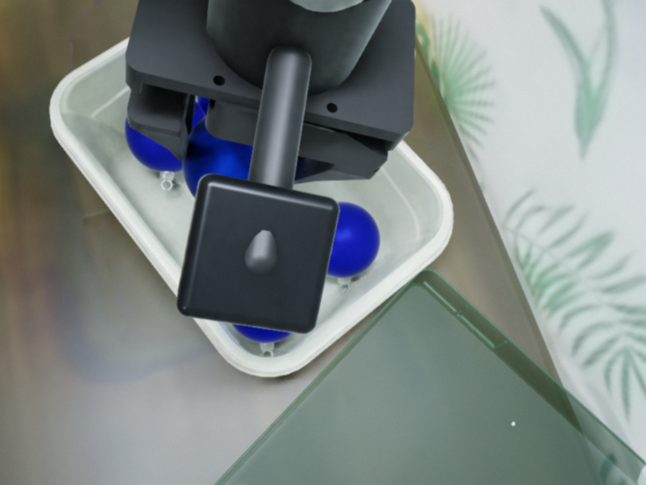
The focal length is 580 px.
Query: What's the distance to the spot at pixel 313,138 from the camera position? Use cm.
Result: 22.0 cm.
Query: In this picture, how far from the camera is the spot at pixel 307,343? Use cm.
Result: 31.1 cm.
Query: The spot at pixel 240,71 is how far from the camera? Use cm.
Result: 19.6 cm.
Query: Compared with the spot at pixel 157,49, is the spot at pixel 174,139 closer to the camera? (yes/no)
Result: No.
